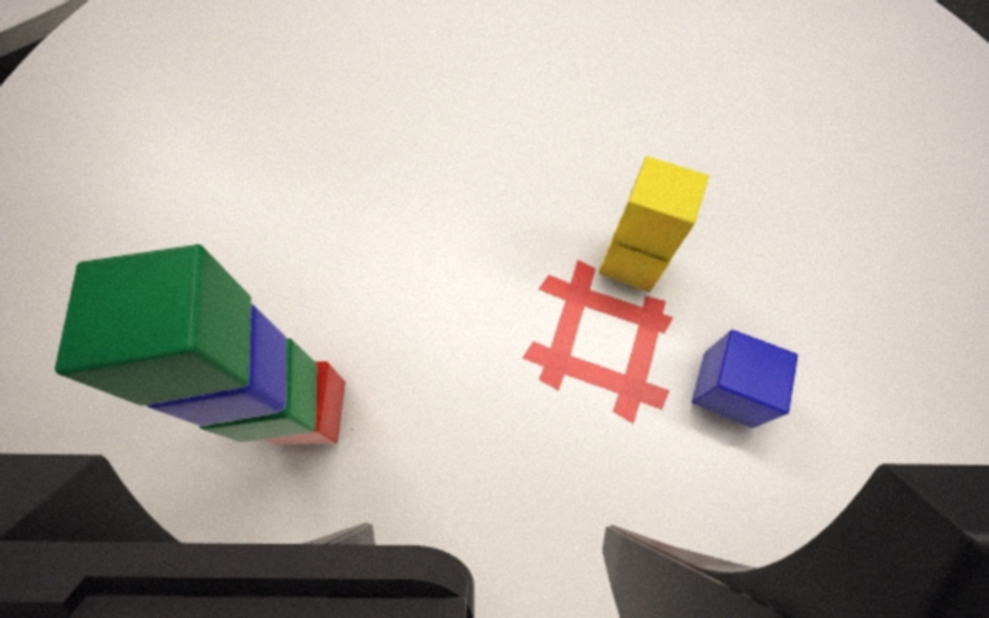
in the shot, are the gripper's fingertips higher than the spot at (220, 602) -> yes
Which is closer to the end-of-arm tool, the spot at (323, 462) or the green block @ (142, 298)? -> the green block @ (142, 298)
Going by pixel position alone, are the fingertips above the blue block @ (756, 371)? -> no
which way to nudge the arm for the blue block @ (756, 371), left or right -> right
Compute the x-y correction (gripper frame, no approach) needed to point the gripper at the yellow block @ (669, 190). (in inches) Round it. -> 5 inches right, 3 inches up
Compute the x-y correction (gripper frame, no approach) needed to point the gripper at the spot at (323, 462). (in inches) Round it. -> 5 inches left, 5 inches down
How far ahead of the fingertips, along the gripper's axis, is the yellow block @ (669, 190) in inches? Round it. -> 9 inches
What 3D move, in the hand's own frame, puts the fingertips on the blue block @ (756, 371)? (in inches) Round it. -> 7 inches right, 2 inches down, 7 inches forward
